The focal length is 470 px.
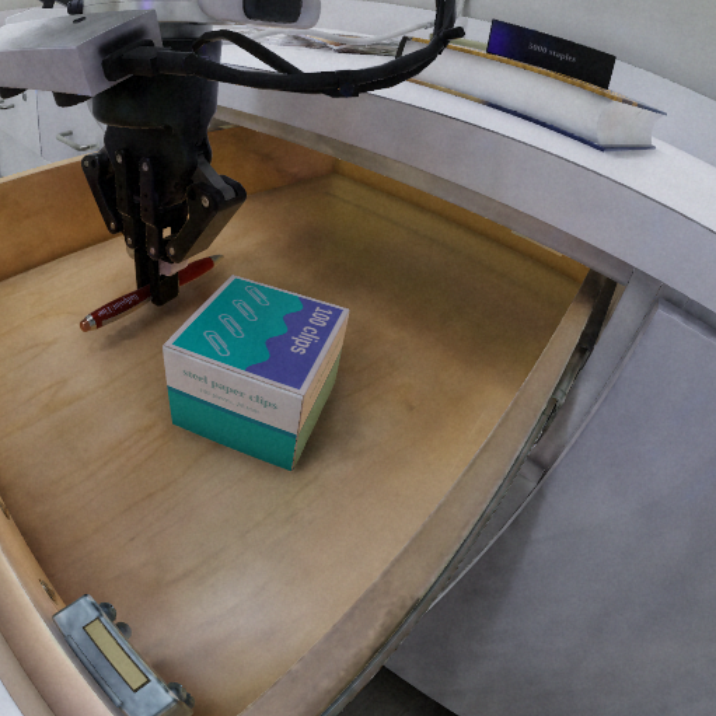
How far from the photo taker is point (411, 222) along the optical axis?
0.501 m

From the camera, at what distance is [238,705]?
14.1 cm

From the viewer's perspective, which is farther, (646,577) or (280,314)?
(646,577)

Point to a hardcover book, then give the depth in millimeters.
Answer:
(591, 107), 259 millimeters

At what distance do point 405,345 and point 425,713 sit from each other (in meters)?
0.768

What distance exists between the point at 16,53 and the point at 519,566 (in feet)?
1.577

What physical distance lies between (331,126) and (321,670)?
30.4cm

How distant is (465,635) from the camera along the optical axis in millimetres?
477

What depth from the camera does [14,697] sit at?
0.055 metres

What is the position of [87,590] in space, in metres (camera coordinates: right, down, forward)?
(-0.112, 0.103, 0.159)

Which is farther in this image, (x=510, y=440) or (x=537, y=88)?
(x=537, y=88)

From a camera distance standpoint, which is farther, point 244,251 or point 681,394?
point 244,251

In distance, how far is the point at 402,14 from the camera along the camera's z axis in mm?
725

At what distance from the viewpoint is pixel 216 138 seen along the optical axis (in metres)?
0.406

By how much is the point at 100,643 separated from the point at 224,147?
44.3 cm

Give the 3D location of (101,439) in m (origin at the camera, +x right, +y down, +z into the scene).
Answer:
(-0.135, 0.046, 0.219)

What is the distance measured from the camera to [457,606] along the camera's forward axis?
45.7cm

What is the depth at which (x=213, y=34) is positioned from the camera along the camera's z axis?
6.57 inches

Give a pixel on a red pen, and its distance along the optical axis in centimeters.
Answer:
(116, 313), 26.7 centimeters
